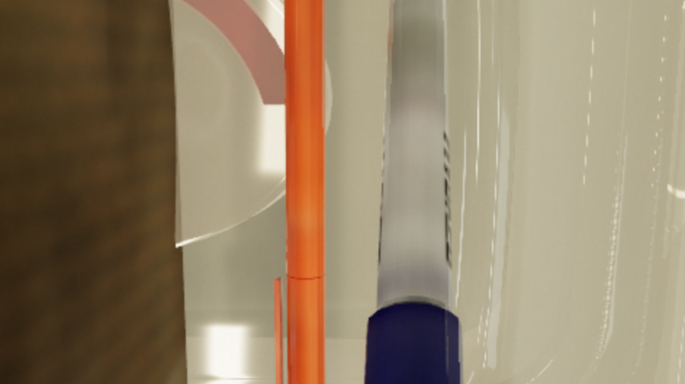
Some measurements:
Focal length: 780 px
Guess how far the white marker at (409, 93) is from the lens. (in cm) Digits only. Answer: 13.6
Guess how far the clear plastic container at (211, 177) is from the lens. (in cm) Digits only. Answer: 19.5
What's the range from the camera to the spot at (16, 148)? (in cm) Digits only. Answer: 11.9
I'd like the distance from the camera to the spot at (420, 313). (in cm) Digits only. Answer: 10.9
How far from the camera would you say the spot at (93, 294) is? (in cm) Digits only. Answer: 14.8
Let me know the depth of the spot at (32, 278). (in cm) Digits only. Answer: 12.4
